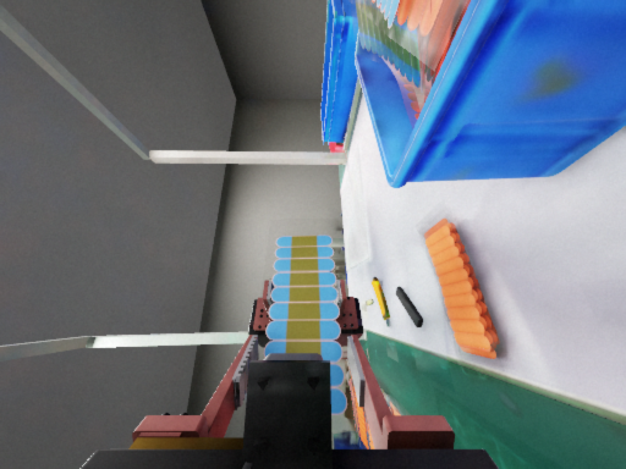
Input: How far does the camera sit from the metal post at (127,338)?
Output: That's 832 millimeters.
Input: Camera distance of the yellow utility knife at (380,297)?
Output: Roughly 597 millimeters from the viewpoint.
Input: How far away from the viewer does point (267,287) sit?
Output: Roughly 191 millimeters.
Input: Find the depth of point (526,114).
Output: Roughly 130 millimeters from the viewpoint.
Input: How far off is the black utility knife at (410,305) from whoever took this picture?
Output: That's 428 millimeters.
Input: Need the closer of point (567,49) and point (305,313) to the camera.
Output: Point (567,49) sits closer.
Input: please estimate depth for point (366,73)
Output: That's 287 millimeters.
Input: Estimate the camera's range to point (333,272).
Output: Roughly 203 millimeters.
